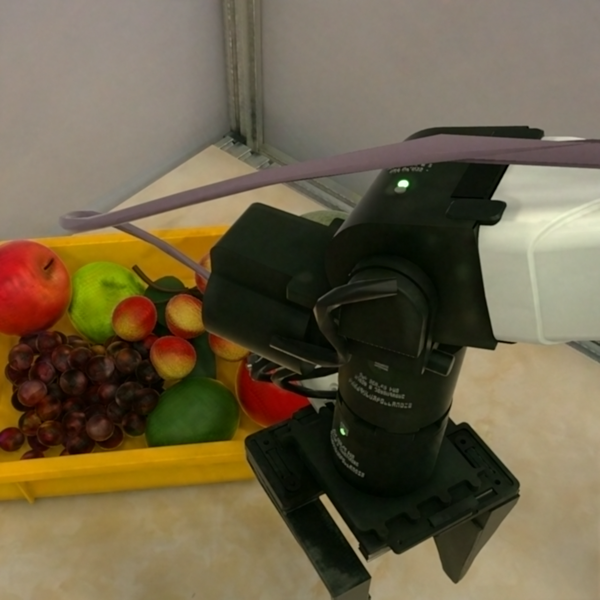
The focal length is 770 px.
Say the depth of the dark purple grapes @ column 85, row 393. I need it in centimeters. No need to be exact. Don't use digits. sixty-three centimetres
Which one's further back, pixel column 380, row 407 or pixel column 113, row 123? pixel column 113, row 123
What's the depth to pixel column 576, row 7 (centimeters)? No need to be exact. Don't use digits. sixty-three centimetres
